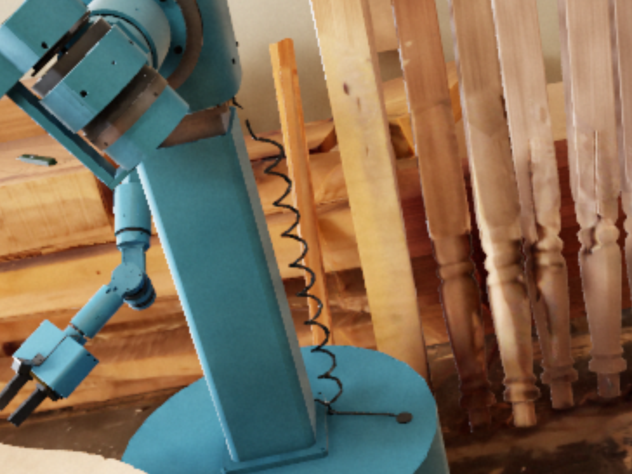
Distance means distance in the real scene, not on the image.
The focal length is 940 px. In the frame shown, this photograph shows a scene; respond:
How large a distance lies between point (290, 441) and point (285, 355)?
0.164m

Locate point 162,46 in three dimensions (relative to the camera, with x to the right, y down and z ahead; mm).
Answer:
(-170, -212, 1063)

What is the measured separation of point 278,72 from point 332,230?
353mm

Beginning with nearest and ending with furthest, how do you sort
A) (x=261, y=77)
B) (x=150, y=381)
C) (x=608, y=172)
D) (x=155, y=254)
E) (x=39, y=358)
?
(x=39, y=358)
(x=608, y=172)
(x=155, y=254)
(x=150, y=381)
(x=261, y=77)

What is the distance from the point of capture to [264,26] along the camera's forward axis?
2765 millimetres

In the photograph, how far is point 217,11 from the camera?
4.050ft

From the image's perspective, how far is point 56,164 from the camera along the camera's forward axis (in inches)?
83.06

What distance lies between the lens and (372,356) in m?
1.759

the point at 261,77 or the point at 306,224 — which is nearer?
the point at 306,224

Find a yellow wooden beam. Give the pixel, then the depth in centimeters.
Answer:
(389, 252), 190.9 centimeters

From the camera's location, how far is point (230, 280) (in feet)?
4.592

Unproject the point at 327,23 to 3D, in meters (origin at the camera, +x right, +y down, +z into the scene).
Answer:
(0.023, -0.429, 1.906)

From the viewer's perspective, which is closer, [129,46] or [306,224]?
[129,46]

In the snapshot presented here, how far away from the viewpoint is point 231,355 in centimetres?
145.3

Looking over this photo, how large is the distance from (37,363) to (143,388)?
0.655 metres

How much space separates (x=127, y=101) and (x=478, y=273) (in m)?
1.330

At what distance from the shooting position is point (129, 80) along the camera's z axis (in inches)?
35.77

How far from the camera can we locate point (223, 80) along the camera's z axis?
1250 mm

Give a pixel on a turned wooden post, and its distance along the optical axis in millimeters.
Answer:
(506, 205), 1899 millimeters
